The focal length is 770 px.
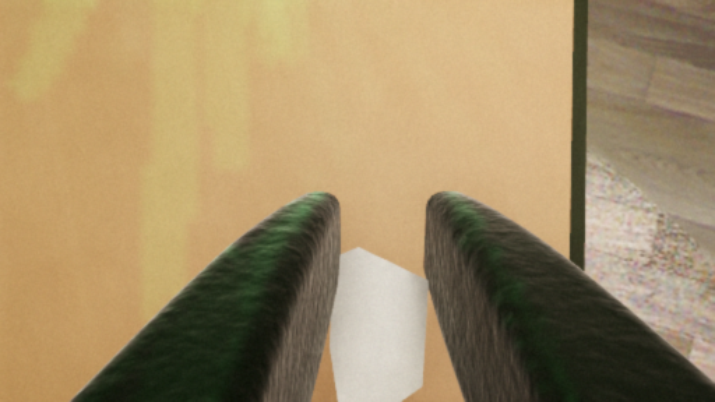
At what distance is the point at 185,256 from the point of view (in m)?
0.17

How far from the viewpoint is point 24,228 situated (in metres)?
0.17

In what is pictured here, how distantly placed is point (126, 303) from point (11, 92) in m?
0.06

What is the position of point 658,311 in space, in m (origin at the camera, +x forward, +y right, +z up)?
(0.920, 0.362, -0.133)

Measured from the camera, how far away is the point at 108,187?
0.17m

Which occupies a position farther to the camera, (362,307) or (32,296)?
(32,296)

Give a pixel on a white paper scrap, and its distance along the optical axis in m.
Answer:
(390,328), 0.098 m

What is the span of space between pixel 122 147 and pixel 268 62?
0.126 ft

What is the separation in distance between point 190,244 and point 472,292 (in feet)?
0.34

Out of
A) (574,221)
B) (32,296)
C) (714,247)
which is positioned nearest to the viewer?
(32,296)

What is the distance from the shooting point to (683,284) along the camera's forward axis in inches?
36.44

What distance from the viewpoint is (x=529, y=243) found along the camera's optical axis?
7.8 centimetres

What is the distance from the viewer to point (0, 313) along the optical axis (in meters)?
0.17

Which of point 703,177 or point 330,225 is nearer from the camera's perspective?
point 330,225

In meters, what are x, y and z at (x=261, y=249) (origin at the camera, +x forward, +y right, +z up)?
(0.076, -0.010, -0.005)

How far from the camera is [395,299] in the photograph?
3.90 inches

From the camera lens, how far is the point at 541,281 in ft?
0.23

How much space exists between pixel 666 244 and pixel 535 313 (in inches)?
37.15
